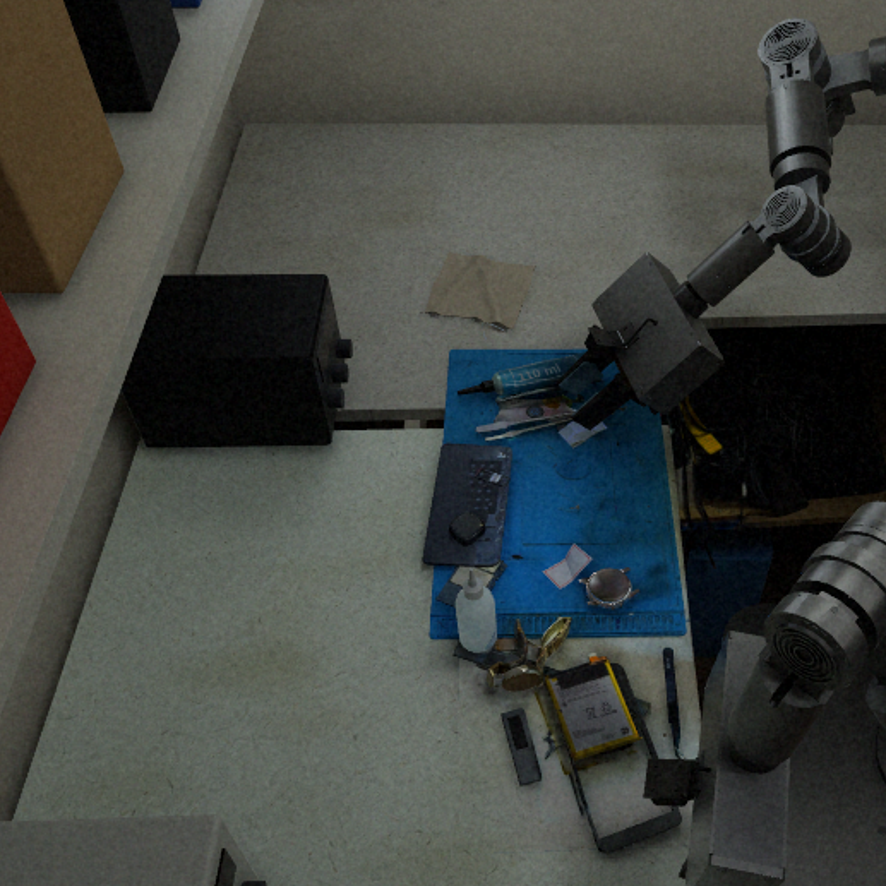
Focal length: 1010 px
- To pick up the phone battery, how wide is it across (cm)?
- Roughly 6.1 centimetres.
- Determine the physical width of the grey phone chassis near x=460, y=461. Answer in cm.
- Roughly 7.7 centimetres.
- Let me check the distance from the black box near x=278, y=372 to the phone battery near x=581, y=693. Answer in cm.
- Roughly 44.2 centimetres.
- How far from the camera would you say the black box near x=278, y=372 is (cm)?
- Roughly 101.7 centimetres.
